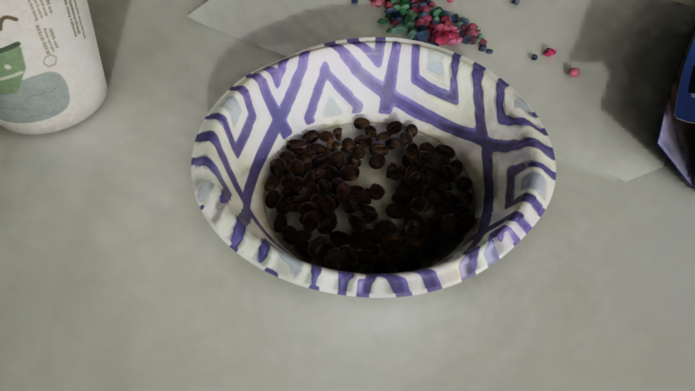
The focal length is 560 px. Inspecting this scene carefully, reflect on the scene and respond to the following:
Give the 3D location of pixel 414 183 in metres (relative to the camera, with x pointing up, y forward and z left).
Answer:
(0.005, 0.254, -0.030)

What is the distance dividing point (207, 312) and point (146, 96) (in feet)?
0.472

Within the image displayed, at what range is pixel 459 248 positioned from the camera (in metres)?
0.234

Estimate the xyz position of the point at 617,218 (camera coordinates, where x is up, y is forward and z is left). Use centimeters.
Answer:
(-1.1, 25.8, -12.4)

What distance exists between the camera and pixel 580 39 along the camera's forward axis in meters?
0.347

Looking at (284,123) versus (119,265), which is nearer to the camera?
(119,265)

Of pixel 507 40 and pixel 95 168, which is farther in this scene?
pixel 507 40

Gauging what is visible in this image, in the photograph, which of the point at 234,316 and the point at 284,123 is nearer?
the point at 234,316

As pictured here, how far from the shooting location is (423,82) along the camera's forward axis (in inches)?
11.16

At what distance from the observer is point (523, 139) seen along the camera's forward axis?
243mm

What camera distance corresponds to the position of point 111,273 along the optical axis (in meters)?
0.236

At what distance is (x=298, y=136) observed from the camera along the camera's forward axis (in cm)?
28.6

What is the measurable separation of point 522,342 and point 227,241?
119 mm

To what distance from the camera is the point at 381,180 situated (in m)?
0.270

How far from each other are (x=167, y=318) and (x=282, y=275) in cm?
5.8

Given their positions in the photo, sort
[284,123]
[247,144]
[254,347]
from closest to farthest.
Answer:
[254,347] < [247,144] < [284,123]

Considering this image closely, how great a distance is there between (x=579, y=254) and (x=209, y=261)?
0.526ft

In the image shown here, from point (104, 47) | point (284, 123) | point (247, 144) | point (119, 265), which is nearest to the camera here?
point (119, 265)

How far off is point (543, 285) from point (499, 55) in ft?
0.517

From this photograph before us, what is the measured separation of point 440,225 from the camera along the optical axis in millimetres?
243

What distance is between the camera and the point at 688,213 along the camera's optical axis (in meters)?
0.260

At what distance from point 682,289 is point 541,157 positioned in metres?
0.081

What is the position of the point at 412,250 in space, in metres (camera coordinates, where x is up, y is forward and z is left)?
(-0.023, 0.236, -0.027)
